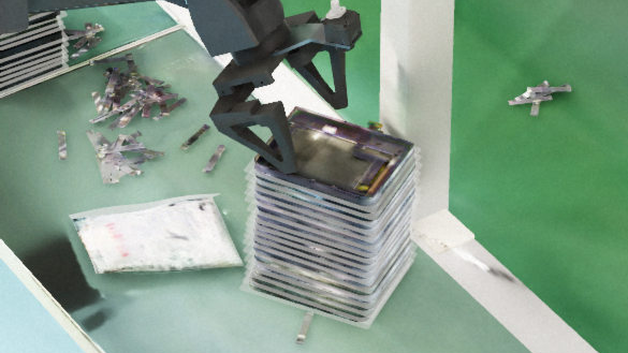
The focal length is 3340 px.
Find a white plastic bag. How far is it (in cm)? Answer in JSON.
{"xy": [168, 237], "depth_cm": 311.7}
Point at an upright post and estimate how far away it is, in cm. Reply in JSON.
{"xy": [426, 108], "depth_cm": 308.5}
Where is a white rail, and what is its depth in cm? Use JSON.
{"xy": [544, 323], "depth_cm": 305.7}
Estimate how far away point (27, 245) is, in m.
3.124
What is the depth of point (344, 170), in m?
2.991
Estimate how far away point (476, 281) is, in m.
3.099
